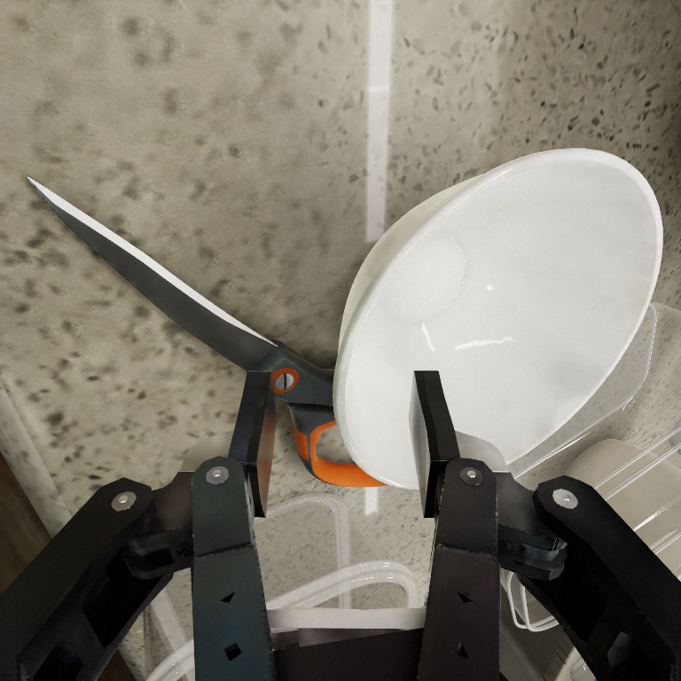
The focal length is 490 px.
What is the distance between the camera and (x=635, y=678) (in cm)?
9.2

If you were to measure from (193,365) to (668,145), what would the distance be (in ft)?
0.785

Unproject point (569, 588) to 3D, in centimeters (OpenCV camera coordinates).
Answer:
(5.1, 5.5, 11.0)

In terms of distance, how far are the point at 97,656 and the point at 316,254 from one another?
0.437ft

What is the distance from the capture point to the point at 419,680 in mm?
72

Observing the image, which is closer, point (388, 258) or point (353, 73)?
point (388, 258)

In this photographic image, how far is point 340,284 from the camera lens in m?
0.194

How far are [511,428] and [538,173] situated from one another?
10.8cm

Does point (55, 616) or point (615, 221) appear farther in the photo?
point (615, 221)

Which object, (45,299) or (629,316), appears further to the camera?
(629,316)

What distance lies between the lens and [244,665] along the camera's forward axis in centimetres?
7.3

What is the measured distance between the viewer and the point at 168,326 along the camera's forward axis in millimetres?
172

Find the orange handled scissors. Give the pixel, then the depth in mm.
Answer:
[301,383], 194 mm

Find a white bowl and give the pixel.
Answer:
[550, 256]

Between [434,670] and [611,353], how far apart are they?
0.161m

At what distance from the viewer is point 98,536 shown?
0.096m

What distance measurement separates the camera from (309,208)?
17.2cm

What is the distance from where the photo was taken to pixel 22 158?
0.129 m

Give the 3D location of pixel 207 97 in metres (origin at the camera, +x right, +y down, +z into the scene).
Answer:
(-0.038, -0.069, 0.140)
